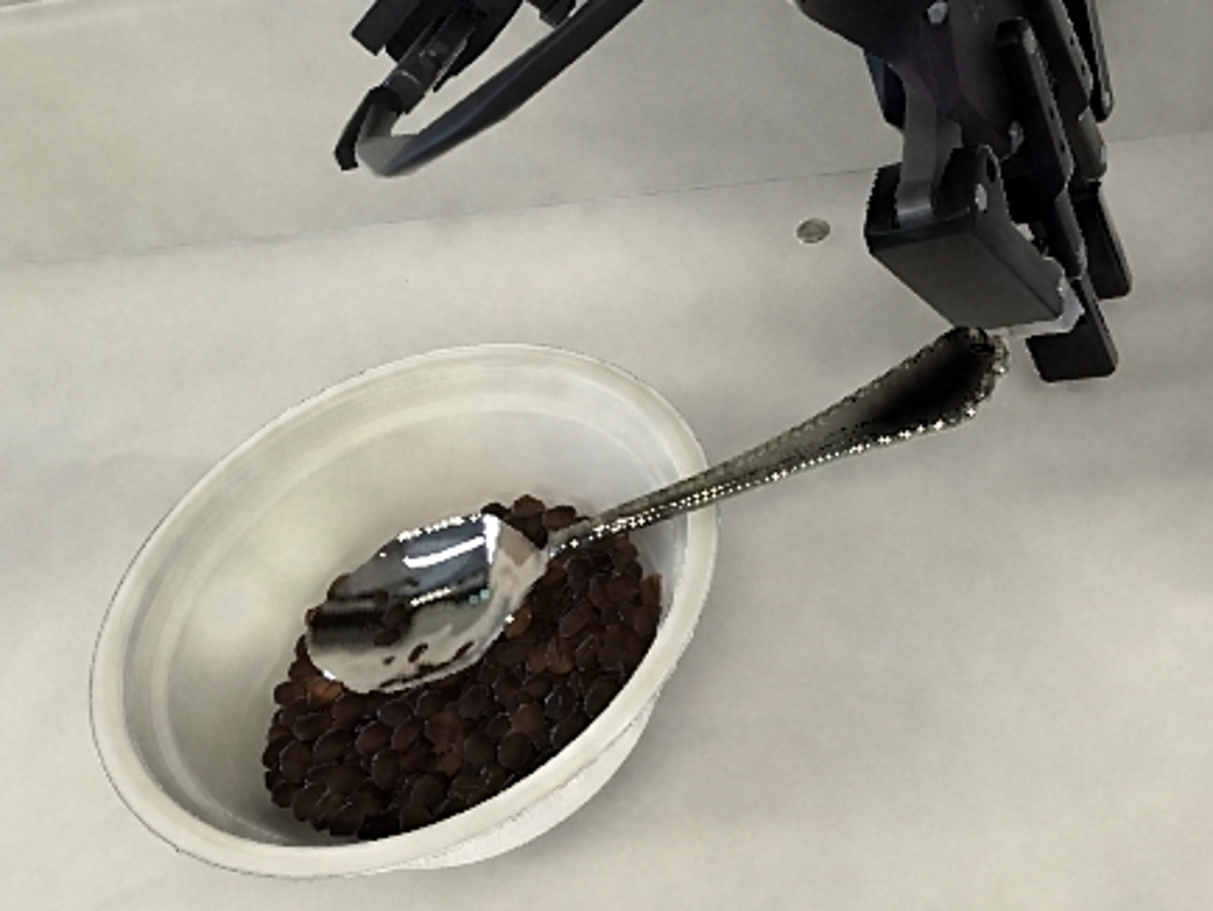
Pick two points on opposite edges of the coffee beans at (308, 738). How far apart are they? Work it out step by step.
Real size ~ 3.2 cm
Edge pixels: (263, 775), (370, 690)
Size in pixels = sqrt((370 - 263)**2 + (775 - 690)**2) = 137 px
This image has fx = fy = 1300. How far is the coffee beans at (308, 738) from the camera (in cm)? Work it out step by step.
Distance from the camera = focal length * real size / size in pixels = 1300 * 3.2 / 137 = 30.4 cm
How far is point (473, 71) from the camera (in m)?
0.462
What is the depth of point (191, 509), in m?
0.344
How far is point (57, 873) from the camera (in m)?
0.347
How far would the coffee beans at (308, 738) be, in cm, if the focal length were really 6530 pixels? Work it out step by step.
Distance from the camera = focal length * real size / size in pixels = 6530 * 3.2 / 137 = 152.5 cm
